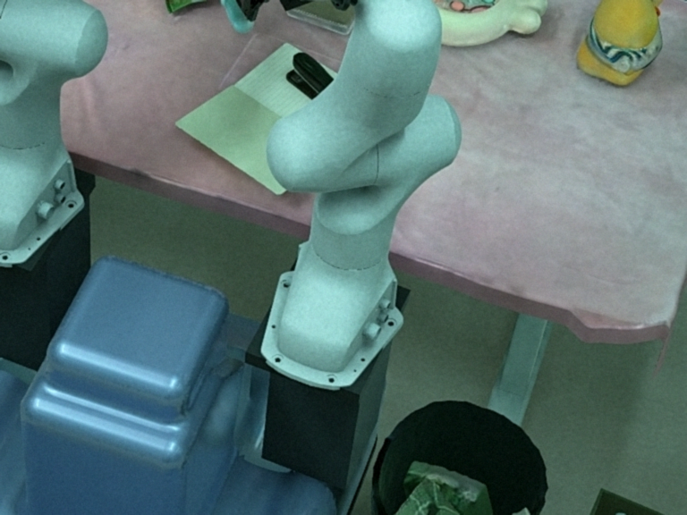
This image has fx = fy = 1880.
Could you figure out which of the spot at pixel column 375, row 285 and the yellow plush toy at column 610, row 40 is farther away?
the yellow plush toy at column 610, row 40
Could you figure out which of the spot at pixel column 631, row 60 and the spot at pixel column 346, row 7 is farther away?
the spot at pixel column 631, row 60
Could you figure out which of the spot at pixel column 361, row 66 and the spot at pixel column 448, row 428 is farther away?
the spot at pixel column 448, row 428
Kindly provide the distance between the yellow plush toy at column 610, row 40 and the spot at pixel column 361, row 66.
0.87m
